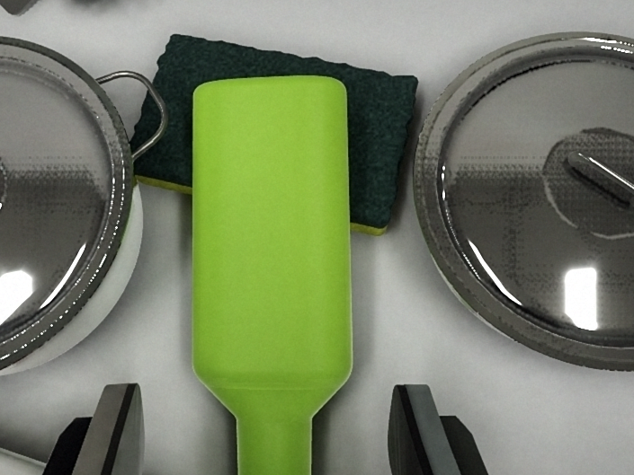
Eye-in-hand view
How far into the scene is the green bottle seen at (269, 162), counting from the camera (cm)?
16.2 cm.
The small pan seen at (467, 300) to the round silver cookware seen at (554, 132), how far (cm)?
5.4 cm.
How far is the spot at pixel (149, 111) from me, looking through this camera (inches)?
7.8 in.
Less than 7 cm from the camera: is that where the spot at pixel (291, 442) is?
No.
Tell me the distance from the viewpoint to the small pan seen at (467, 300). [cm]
16.9 cm.
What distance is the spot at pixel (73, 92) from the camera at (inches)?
7.0 in.
